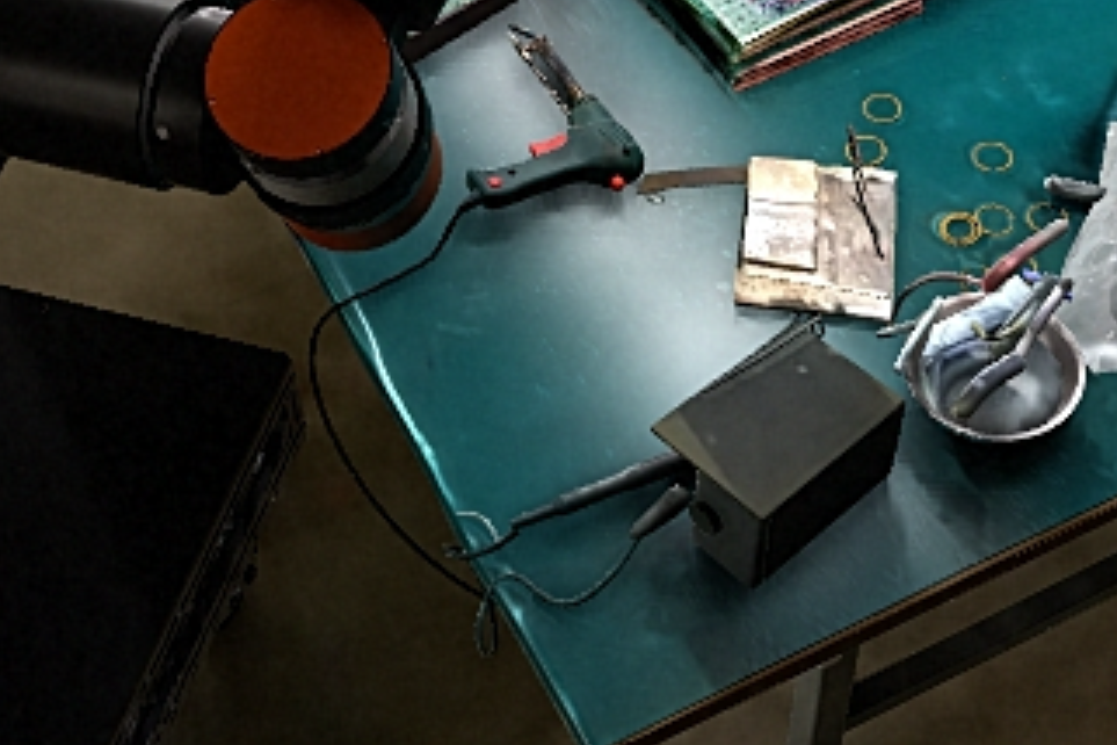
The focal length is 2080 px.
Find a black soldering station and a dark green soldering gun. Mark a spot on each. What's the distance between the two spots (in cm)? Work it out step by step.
Black soldering station: at (798, 419), depth ≈ 143.4 cm
Dark green soldering gun: at (600, 154), depth ≈ 167.4 cm
Offset across the image ≈ 23.9 cm
Depth offset = 167.4 - 143.4 = 24.0 cm
Total distance = √(offset across the image² + depth offset²) = √(23.9² + 24.0²) = 33.9 cm
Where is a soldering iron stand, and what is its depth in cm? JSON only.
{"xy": [864, 262], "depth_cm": 163.3}
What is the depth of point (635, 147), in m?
1.680
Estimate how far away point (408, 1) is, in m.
1.299
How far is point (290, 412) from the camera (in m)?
2.049
